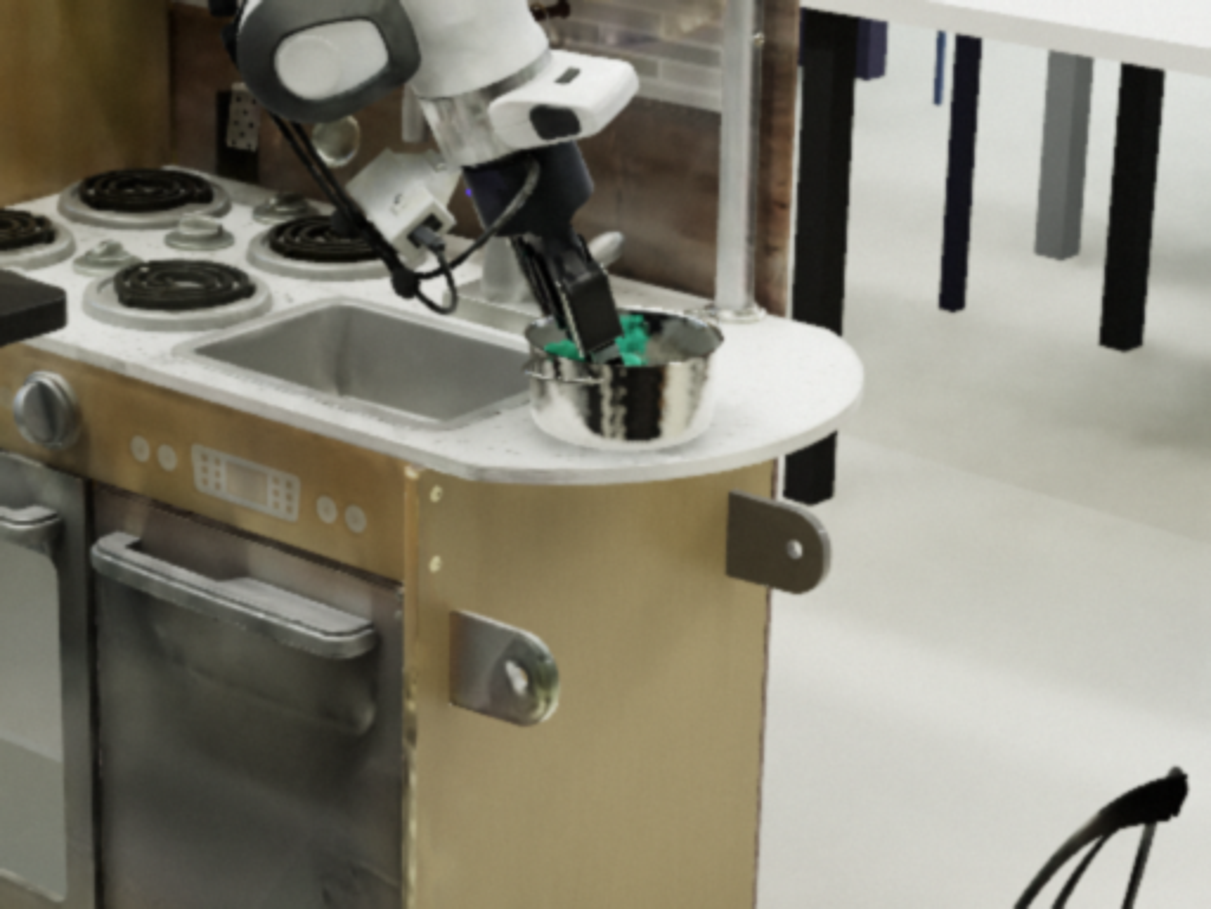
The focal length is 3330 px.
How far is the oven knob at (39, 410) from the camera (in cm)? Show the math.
Physical span ≈ 4.7 cm
Edge pixels: (32, 379), (48, 444)
Apparent span = √((48 − 32)² + (444 − 379)²) = 67 px
Distance from the camera = focal length × physical span ÷ apparent span = 3330 × 4.7 ÷ 67 = 233.6 cm
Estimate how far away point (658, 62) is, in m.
2.37
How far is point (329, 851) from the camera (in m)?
2.27
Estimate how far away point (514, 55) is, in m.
2.02
